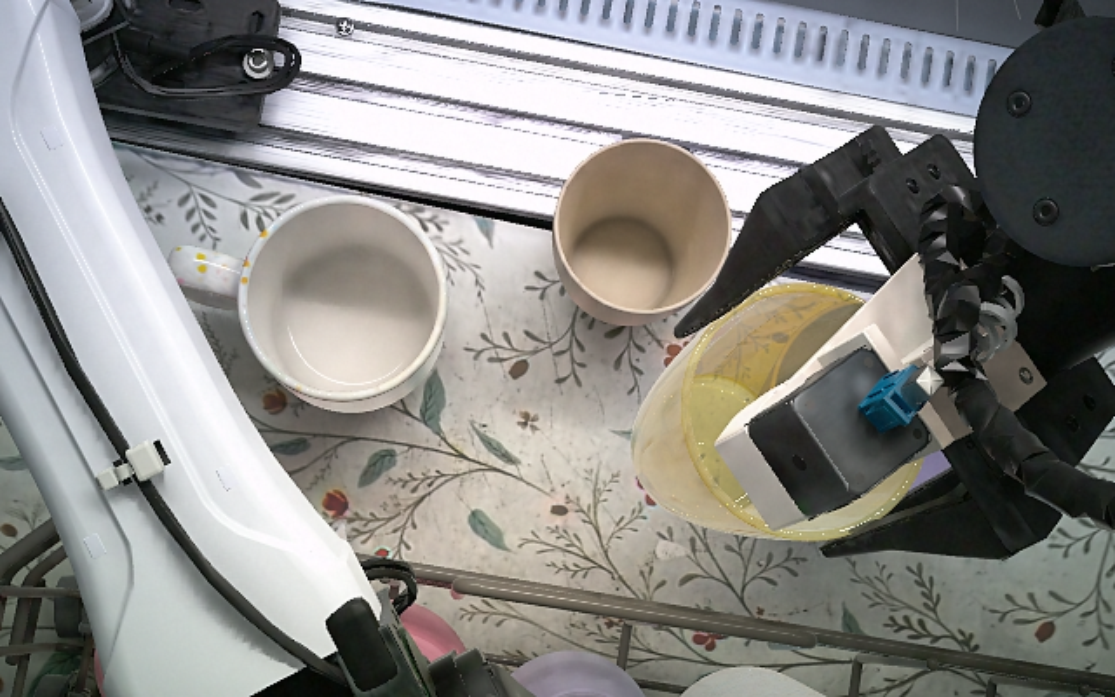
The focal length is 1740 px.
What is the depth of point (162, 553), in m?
0.39
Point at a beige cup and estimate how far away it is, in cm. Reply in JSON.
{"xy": [628, 225], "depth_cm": 85.5}
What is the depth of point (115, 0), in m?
0.70
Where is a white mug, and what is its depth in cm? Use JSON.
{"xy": [307, 297], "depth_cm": 83.6}
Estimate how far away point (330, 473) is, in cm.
83.5
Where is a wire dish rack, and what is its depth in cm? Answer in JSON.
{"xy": [1075, 683], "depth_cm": 68.6}
